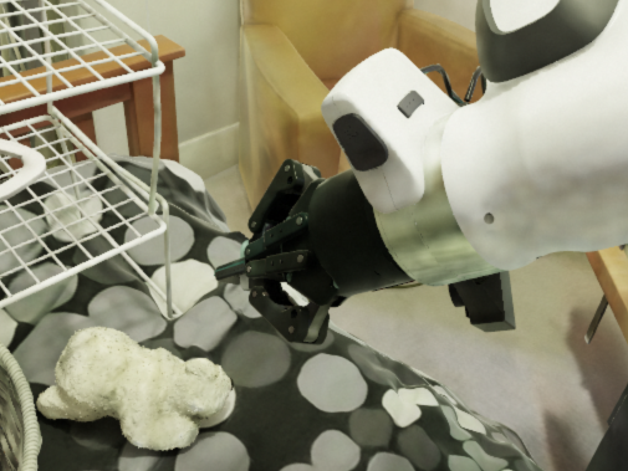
What distance separates the wire shelf at column 23, row 103 from the white clothes hanger at column 9, row 189? Roughly is fine. approx. 11 cm
For this image, determine the depth of the white clothes hanger at column 9, row 189. Roughly is fine. approx. 43 cm
Does the wire shelf at column 23, row 103 or the cream plush animal at column 132, row 379 sit farther from the camera? the cream plush animal
Give me the depth of pixel column 372, row 256. Roughly is fine. approx. 38 cm
Find the depth of pixel column 259, row 8. Roughly is fine. approx. 204 cm
camera distance: pixel column 455, row 337 less than pixel column 166, row 114? no
what's the gap in depth from pixel column 465, row 224 to pixel column 289, row 97
Roughly is fine. approx. 131 cm
Please estimate how far pixel column 455, row 337 lies from pixel column 289, row 97. Roughly is fine. approx. 80 cm
